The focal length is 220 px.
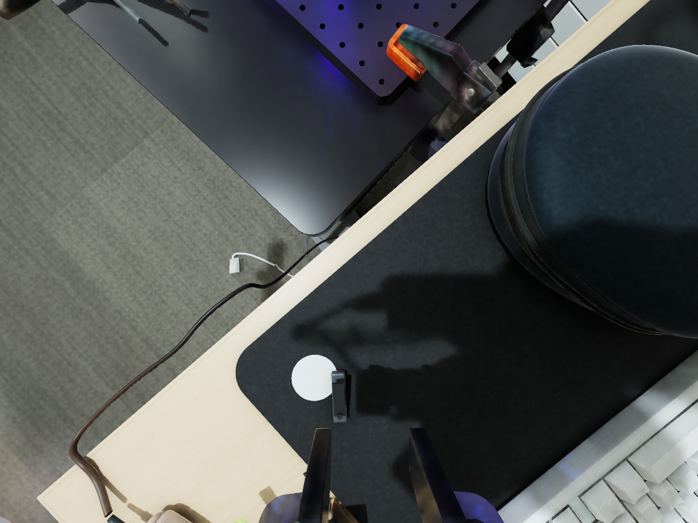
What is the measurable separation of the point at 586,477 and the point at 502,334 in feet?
0.390

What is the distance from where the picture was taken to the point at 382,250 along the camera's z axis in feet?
0.610

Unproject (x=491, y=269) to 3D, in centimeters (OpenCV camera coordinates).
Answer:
(12.2, 0.7, 18.9)

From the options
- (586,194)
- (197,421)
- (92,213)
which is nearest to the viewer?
(586,194)

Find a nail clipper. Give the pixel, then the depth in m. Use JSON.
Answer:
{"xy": [341, 398], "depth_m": 0.171}

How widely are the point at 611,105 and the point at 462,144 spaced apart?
85mm

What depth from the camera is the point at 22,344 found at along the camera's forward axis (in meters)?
0.894

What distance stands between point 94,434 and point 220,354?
1334 millimetres

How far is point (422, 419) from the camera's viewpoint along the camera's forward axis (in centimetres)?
18.6

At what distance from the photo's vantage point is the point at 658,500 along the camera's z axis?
0.536 feet

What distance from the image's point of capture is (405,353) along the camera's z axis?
186mm

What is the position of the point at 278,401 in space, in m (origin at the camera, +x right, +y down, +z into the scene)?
(-0.058, 0.116, 0.182)

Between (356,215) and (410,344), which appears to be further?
(356,215)

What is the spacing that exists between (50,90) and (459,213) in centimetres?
163.4

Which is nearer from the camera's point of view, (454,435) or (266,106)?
(454,435)

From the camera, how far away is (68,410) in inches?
35.38

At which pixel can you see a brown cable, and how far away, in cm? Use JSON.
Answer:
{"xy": [93, 474], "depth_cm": 17.7}

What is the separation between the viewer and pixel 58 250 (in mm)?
901

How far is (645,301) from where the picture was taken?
0.128m
